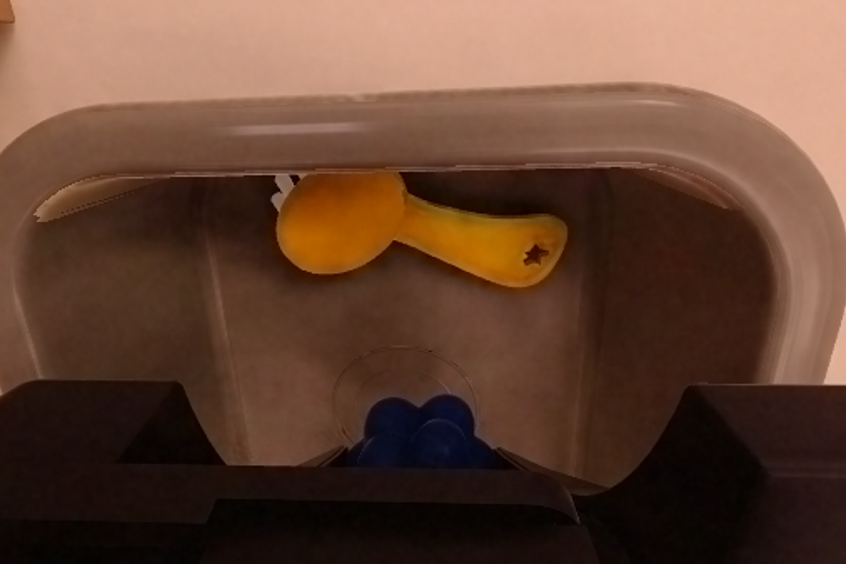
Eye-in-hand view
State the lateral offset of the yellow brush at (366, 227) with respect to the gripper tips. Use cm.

Close to 1.6 centimetres to the left.

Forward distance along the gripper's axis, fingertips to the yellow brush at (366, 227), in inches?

0.4 inches ahead.

